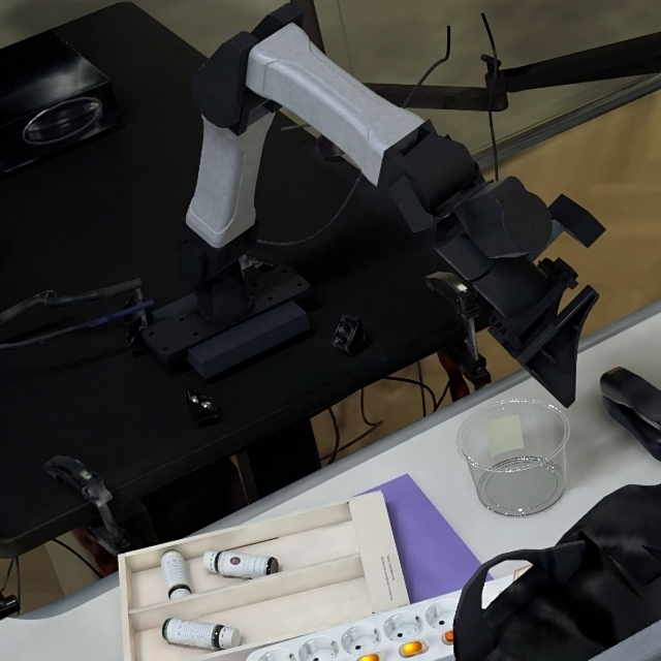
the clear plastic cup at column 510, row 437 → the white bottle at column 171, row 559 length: 0.38 m.
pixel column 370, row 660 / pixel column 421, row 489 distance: 0.29 m.
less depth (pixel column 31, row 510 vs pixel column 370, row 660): Pixel column 370, row 660.
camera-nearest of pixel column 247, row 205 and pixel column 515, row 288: Pixel column 515, row 288.
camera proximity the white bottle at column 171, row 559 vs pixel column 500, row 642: Pixel column 500, row 642.
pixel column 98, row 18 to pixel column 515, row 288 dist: 1.47 m.
